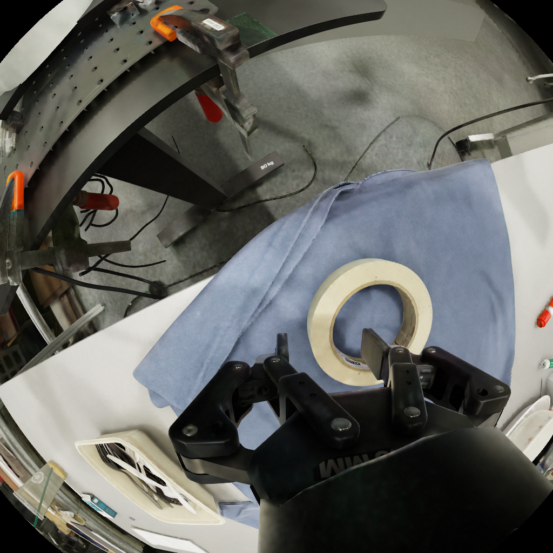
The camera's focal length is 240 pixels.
Please tell me the depth of the tape located at column 329, row 356 as seen from the camera. I need it in centimeters.

about 18.7cm

Work out how far the black plastic fork located at column 110, row 464 is from the camera's viewpoint. I need it in centimeters.

about 21.4cm

Which is farther away in this picture, the white plastic fork located at column 129, row 467 or the surface at column 205, row 431?

the white plastic fork located at column 129, row 467

Say the depth of the surface at column 243, row 413. I need it in centimeters.

about 10.5cm

What depth would a depth sensor at the camera report for the surface at column 510, row 263, in centimeters?

about 19.4cm

Depth reading at the surface at column 297, row 394, in centimeters?

about 8.1cm

Tell me how far it is between the tape located at column 329, row 356 and the white plastic fork located at column 129, row 467. I need it in centimeters.

about 32.7cm

In the actual world, the surface at column 510, row 263 is how far from the surface at column 205, row 431, in centimeters?

about 34.1cm

